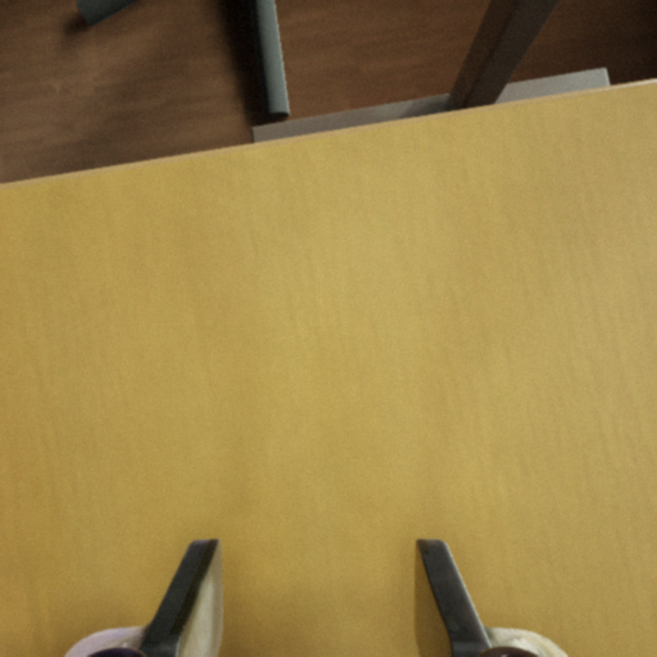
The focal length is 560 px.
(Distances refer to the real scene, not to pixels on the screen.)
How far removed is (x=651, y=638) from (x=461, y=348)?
8.3cm

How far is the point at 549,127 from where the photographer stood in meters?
0.142

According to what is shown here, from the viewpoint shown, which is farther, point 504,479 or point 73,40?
point 73,40

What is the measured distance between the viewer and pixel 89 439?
5.41 inches

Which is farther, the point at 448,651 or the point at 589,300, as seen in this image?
the point at 589,300

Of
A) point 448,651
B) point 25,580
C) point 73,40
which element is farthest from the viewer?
point 73,40

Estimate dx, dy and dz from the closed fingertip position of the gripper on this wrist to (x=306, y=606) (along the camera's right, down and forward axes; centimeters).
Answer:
(-0.3, 1.2, 1.2)

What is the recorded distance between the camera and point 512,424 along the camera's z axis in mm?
138

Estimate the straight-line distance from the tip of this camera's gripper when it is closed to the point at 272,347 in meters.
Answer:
0.054

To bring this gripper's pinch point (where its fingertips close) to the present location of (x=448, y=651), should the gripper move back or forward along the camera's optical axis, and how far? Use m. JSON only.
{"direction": "back", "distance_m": 0.036}

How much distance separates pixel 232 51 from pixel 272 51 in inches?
3.27

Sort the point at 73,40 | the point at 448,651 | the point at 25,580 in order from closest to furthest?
1. the point at 448,651
2. the point at 25,580
3. the point at 73,40

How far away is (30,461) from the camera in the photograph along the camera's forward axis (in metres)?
0.137

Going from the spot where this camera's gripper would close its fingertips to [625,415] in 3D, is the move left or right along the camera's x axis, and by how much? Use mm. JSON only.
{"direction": "right", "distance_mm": 75}

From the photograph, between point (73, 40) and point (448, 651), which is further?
point (73, 40)

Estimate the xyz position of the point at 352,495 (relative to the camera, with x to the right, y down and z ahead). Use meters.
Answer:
(0.006, 0.041, 0.137)

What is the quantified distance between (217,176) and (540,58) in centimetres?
93.5

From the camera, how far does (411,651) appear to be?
5.29 inches

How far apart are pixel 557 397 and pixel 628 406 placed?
0.017m

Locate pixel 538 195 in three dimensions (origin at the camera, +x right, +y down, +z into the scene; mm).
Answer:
(53, -33, 141)

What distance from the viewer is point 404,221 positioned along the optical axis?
0.461 ft

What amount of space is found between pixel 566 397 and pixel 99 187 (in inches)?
5.03

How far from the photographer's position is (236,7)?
91.0 cm

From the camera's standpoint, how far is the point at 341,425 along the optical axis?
138mm

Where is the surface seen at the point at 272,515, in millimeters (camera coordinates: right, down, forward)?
(-14, 45, 136)

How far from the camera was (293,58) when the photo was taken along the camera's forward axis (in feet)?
2.969

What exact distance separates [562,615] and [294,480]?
0.072 metres
